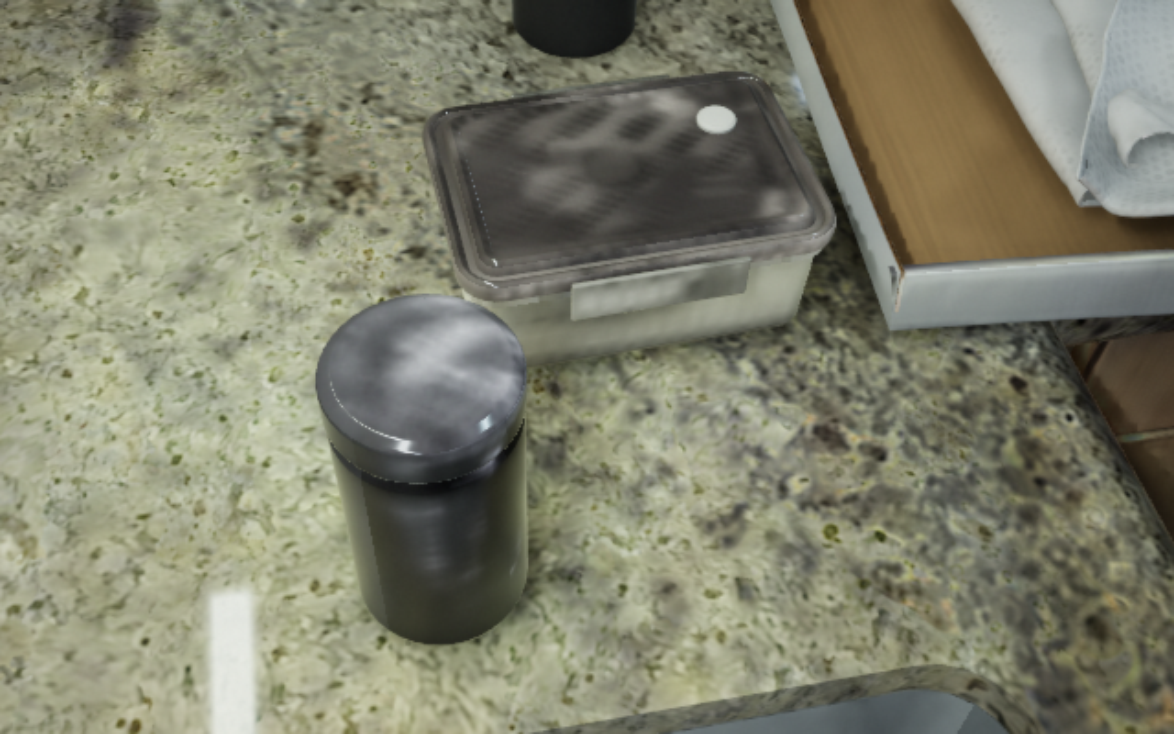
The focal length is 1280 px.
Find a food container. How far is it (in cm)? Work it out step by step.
Position in the image: (571, 182)
Edge pixels: (447, 243), (819, 181)
Apparent size = sqrt((819 - 447)^2 + (243 - 181)^2) = 377 px
Real size: about 16.5 cm
Depth = focal length * real size / apparent size = 1280 * 16.5 / 377 = 56.0 cm
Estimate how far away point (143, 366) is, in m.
0.567
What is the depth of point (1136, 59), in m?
0.653
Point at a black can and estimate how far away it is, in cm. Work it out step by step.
Position in the image: (404, 413)
Edge pixels: (334, 470), (526, 468)
Apparent size = sqrt((526 - 334)^2 + (470 - 468)^2) = 192 px
Real size: about 6.3 cm
Depth = focal length * real size / apparent size = 1280 * 6.3 / 192 = 42.0 cm
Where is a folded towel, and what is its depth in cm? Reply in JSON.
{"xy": [1130, 123], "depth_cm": 62.7}
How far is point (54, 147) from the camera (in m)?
0.656
